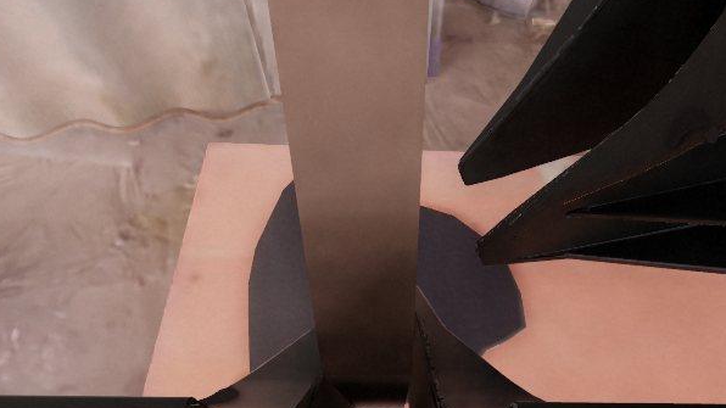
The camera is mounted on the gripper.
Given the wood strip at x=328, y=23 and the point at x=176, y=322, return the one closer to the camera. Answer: wood strip at x=328, y=23
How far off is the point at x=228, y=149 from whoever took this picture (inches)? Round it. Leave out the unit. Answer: 10
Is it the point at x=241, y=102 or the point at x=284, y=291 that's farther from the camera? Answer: point at x=241, y=102
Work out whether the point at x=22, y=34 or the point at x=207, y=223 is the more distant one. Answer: point at x=22, y=34
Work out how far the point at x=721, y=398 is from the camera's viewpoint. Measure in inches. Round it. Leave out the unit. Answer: 7
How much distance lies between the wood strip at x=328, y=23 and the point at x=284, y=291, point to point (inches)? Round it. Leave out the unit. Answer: 7
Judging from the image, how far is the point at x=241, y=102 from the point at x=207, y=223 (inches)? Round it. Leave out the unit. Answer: 10
